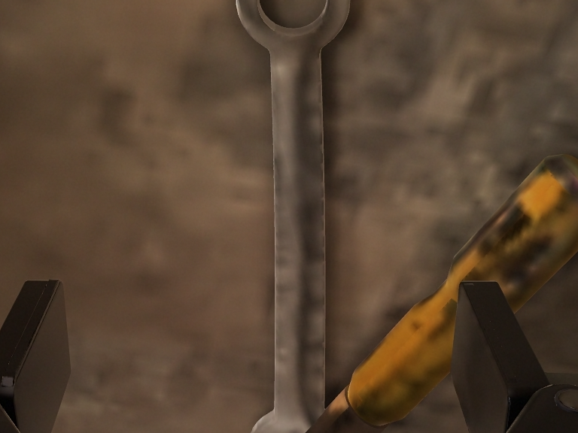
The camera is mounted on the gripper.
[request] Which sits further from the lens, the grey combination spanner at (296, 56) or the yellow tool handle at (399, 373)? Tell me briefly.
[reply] The yellow tool handle is further.
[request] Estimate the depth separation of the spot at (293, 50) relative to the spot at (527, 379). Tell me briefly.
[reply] By about 62mm.
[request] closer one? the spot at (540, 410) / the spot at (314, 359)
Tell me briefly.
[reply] It looks like the spot at (540, 410) is nearer.
